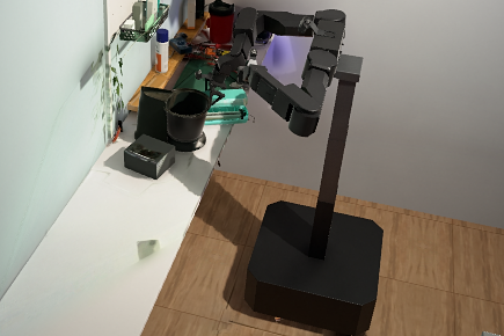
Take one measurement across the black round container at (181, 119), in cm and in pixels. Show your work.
Physical size ≈ 22.4 cm
Endpoints: (175, 138), (192, 89)
Size in the image = √((192 − 175)² + (138 − 89)²) = 52 px
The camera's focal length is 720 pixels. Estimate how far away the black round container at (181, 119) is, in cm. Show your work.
Distance = focal length × physical size / size in the image = 720 × 22.4 / 52 = 310.2 cm
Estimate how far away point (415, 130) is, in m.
3.93
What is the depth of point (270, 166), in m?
4.32
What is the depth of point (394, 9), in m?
3.61
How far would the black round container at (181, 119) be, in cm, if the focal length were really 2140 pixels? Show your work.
Distance = focal length × physical size / size in the image = 2140 × 22.4 / 52 = 921.8 cm
